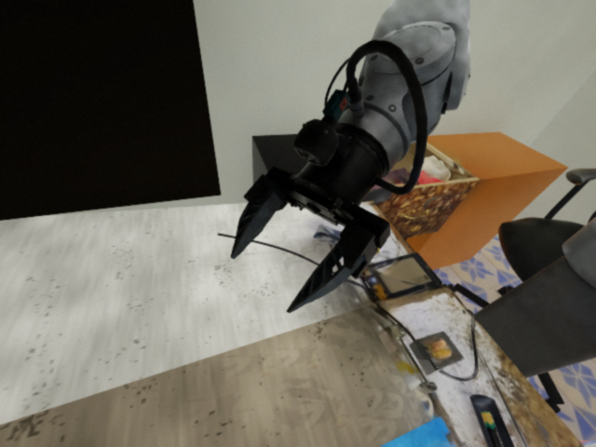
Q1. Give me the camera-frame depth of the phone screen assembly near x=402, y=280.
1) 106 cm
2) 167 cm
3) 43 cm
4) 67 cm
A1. 3

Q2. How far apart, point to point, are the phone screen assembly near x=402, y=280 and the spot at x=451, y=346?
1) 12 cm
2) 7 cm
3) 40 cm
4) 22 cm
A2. 1

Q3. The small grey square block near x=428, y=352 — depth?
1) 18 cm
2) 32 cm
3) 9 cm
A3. 2

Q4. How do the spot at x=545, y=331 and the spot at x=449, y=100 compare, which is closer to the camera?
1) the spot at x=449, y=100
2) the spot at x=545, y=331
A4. 1

